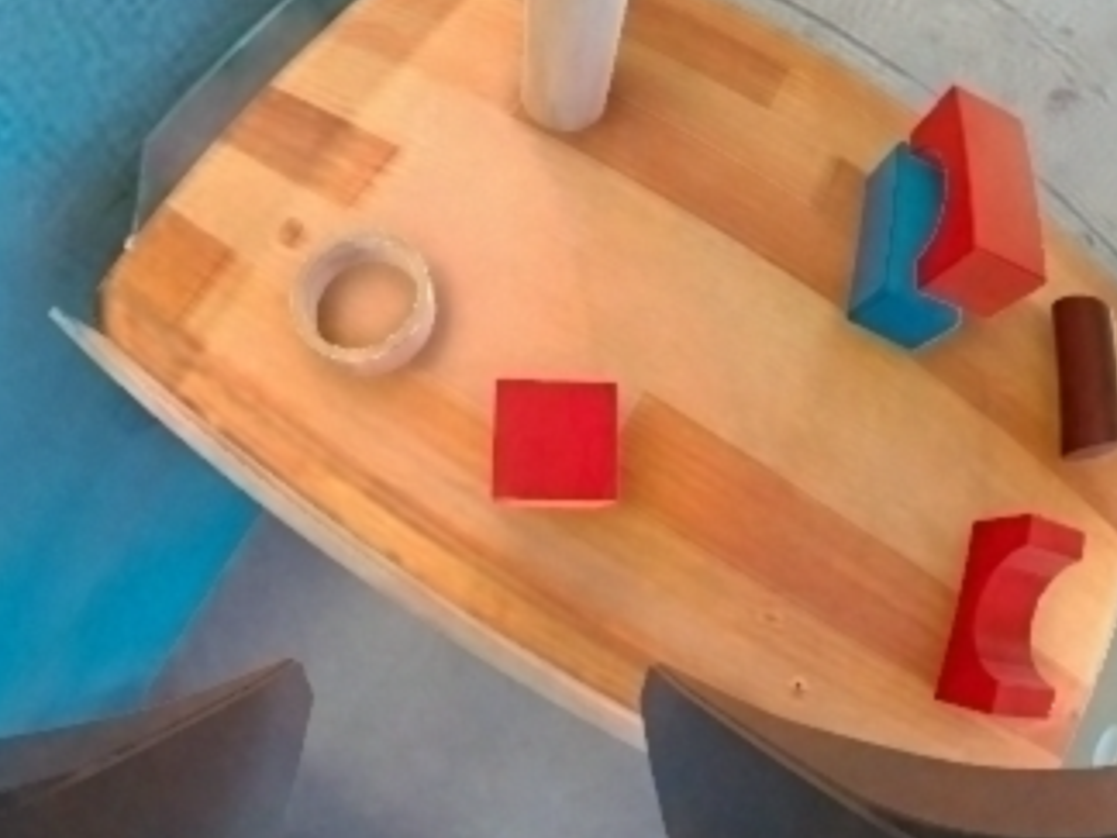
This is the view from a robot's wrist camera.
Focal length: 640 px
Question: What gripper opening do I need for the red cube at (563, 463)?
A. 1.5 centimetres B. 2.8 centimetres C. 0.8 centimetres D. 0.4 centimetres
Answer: B.

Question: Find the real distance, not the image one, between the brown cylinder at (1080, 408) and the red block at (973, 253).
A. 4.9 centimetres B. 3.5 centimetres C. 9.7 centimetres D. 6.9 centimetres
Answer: C.

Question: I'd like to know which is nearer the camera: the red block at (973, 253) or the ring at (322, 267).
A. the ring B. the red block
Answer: B.

